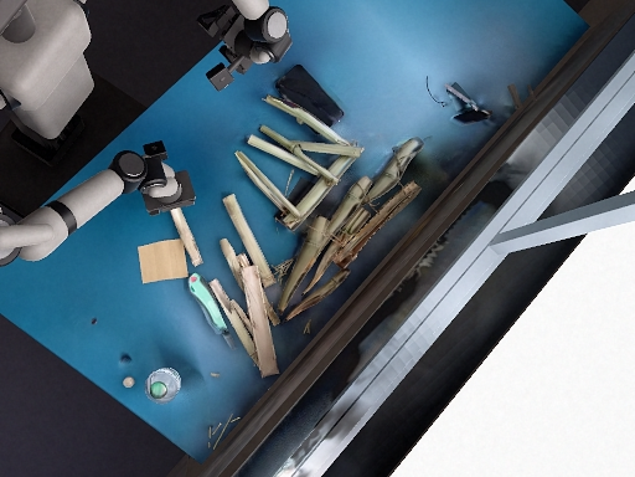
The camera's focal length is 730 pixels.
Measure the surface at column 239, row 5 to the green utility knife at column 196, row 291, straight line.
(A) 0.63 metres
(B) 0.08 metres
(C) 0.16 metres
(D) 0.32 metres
(A)

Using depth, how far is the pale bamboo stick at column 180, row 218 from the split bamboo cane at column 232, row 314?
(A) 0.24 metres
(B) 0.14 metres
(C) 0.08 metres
(A)

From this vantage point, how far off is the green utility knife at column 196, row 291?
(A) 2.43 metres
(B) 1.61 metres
(B)

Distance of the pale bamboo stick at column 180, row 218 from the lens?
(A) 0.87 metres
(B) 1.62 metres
(B)

